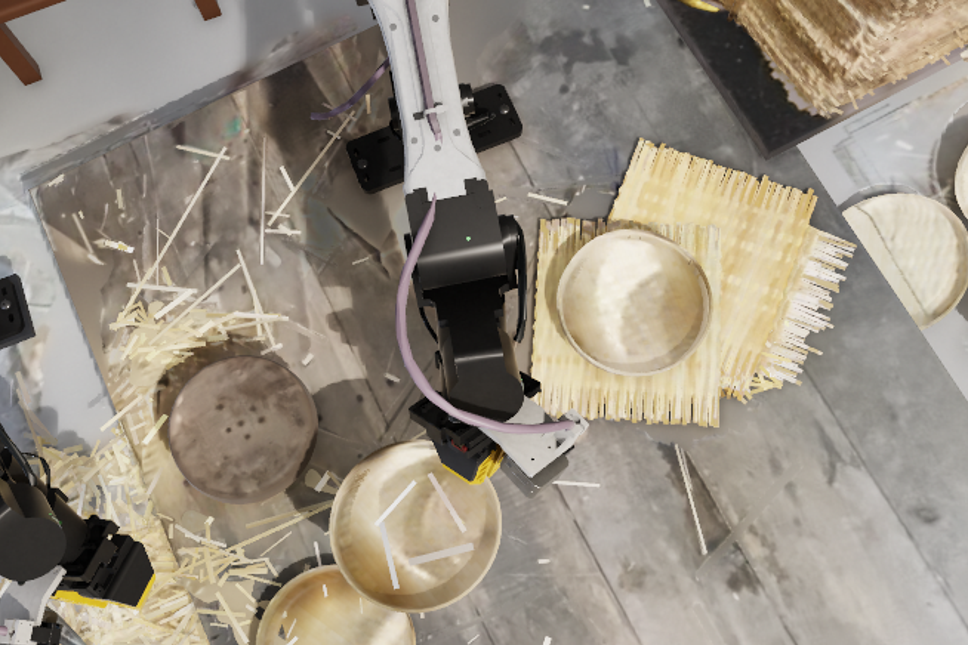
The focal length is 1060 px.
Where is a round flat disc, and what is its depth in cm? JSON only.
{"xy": [233, 409], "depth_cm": 109.8}
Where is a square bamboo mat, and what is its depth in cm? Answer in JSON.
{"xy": [761, 287], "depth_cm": 114.9}
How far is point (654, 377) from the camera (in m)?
1.131
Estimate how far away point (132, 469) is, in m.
1.252
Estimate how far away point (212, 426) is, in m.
1.095
